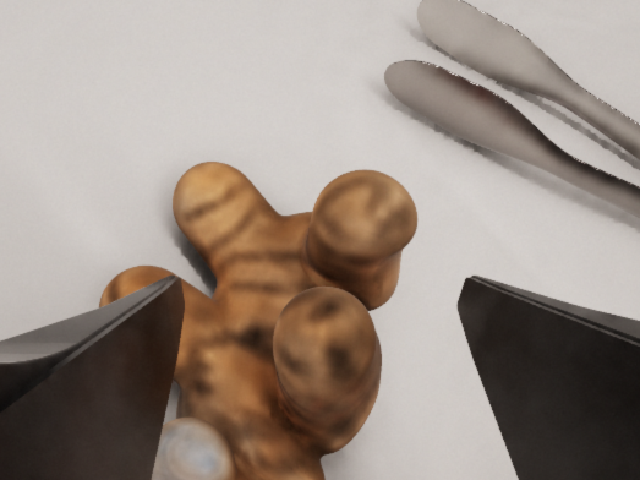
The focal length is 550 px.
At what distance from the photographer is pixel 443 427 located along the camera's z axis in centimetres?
22.9

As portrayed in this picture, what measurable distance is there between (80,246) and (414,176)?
15.1 centimetres

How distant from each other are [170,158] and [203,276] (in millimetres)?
53

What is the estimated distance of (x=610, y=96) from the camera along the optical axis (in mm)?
326

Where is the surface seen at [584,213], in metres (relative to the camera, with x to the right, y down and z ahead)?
(0.129, -0.015, 0.288)

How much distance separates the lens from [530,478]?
4.47 inches

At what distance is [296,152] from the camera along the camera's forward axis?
251 mm

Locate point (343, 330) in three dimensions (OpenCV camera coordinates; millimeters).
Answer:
(5, 19, 131)

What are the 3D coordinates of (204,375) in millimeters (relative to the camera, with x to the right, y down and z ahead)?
(-36, 40, 175)

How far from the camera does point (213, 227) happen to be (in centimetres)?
19.3

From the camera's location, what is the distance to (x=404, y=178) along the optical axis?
0.866 ft

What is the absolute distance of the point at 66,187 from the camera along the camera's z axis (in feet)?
0.703

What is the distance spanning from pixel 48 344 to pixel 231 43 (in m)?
0.222

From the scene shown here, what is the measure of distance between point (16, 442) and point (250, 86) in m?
0.222

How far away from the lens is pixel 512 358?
11.6cm

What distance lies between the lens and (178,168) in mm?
231

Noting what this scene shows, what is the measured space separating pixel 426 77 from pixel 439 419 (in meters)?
0.143
